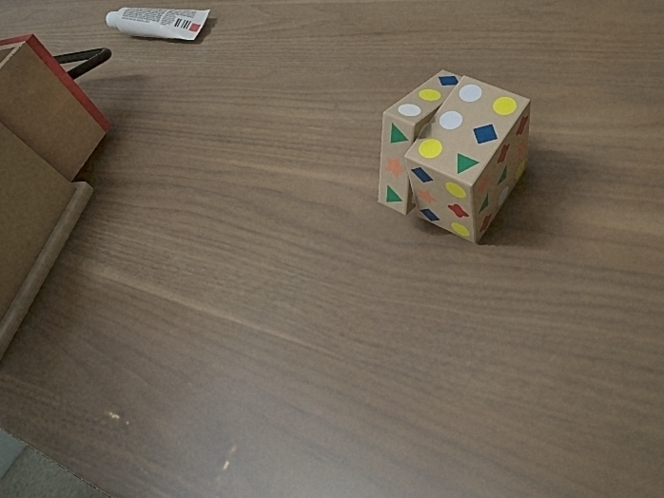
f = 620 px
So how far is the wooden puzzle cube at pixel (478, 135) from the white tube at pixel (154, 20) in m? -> 0.408
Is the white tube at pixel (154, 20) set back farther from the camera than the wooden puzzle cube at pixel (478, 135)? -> Yes.
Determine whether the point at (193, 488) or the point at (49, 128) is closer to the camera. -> point at (193, 488)
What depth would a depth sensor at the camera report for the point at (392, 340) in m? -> 0.309
